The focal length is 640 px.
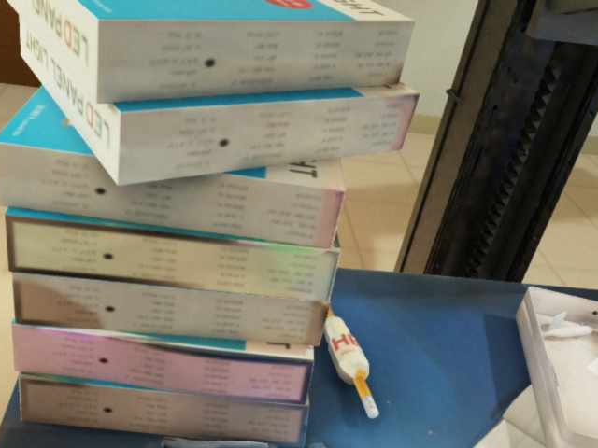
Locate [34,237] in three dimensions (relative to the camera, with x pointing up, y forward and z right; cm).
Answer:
(-0.7, 32.9, -13.7)

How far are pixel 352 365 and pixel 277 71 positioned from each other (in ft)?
0.76

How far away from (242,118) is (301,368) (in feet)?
0.52

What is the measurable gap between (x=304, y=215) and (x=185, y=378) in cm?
12.7

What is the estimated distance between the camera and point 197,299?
360mm

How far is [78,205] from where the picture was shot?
1.072 ft

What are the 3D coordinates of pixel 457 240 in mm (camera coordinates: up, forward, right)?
(-20, 804, 196)

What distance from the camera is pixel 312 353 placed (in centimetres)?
38.5

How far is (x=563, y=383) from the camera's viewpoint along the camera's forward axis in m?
0.49

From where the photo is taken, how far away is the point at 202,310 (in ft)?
1.20

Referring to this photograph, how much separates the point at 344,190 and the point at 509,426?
0.24m

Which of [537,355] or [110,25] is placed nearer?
[110,25]

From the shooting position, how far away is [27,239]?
0.33 metres

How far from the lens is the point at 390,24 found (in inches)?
13.47

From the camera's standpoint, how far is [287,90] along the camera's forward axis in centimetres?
32.6

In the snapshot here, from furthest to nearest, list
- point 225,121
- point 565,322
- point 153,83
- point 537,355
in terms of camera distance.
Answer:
point 565,322 > point 537,355 > point 225,121 > point 153,83

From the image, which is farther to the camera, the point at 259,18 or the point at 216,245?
the point at 216,245

